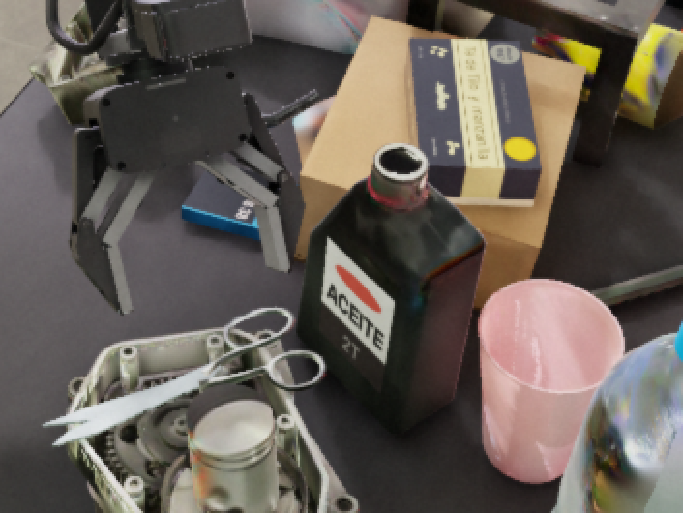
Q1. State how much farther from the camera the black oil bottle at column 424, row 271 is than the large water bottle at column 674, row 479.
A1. about 6.0 in

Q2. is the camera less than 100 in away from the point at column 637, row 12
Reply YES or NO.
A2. YES

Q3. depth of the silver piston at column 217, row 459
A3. about 28.2 in

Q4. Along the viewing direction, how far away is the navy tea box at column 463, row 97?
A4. about 41.4 in

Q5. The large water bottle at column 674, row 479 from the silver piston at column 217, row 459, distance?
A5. about 9.4 in

